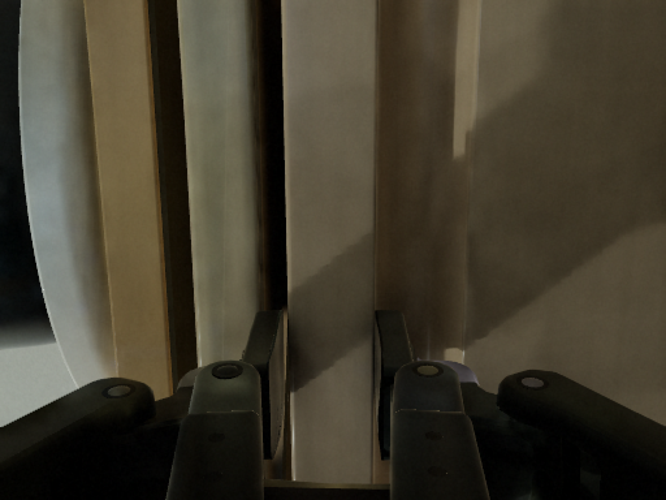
Q1. Need depth of the point at 641,25 from the camera.
A1. 150 mm.

Q2. I need the actual distance from the point at 143,348 to the point at 204,461, not the on-screen one.
A2. 148 mm.

Q3. Depth reading at the point at 239,42?
A3. 193 mm.

Q4. what depth is the point at 204,461 at
A4. 90 mm.

Q5. depth from camera for the point at 31,277
A5. 268 mm.

Q6. Judging by depth only, is the point at 215,193 nearer to the viewer than the point at 215,470? Return a boolean.
A6. False

Q7. What's the distance from my viewpoint to the point at 143,348?
A7. 231 mm.

